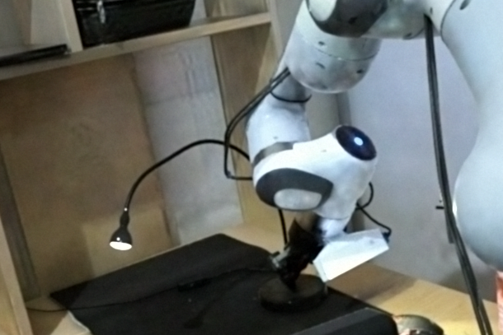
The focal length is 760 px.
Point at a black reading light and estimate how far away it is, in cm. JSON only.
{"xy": [280, 296], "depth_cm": 133.2}
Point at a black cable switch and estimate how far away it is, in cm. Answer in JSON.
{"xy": [183, 285], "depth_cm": 142.7}
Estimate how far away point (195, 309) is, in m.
1.39
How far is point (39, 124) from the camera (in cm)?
147.6
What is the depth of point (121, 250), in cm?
161.8
